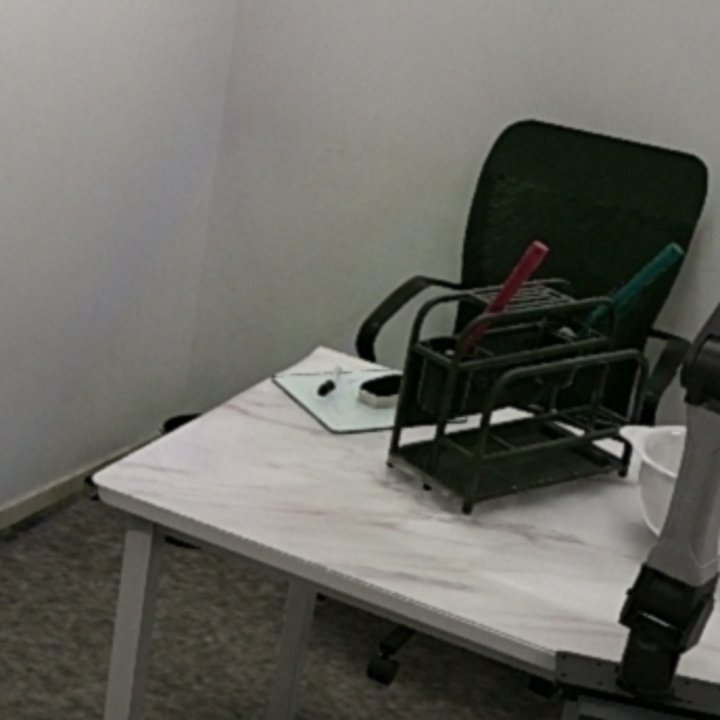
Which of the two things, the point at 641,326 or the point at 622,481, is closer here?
the point at 622,481

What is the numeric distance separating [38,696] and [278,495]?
3.085 ft

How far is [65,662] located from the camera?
2811mm

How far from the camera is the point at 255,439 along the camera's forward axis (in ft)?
7.120

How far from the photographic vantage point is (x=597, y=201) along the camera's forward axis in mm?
3089

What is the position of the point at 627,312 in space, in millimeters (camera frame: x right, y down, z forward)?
(539, -97, 3030)

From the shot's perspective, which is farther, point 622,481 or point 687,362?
point 622,481

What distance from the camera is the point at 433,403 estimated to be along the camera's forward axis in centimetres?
209.2

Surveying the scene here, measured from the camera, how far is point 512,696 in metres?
2.970

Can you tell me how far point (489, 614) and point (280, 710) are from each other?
1.020 m

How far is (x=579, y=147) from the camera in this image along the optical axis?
3.118 meters

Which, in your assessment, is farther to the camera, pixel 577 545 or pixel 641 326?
pixel 641 326

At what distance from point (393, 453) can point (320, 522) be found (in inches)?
9.21

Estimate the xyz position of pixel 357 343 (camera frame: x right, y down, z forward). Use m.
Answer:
(-0.004, -0.033, 3.014)

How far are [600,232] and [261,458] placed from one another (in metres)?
1.218

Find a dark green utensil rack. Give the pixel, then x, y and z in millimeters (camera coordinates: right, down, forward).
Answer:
[495, 447], at (205, 133, 2270)

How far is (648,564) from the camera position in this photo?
164.0cm

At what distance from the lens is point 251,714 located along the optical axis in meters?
2.754
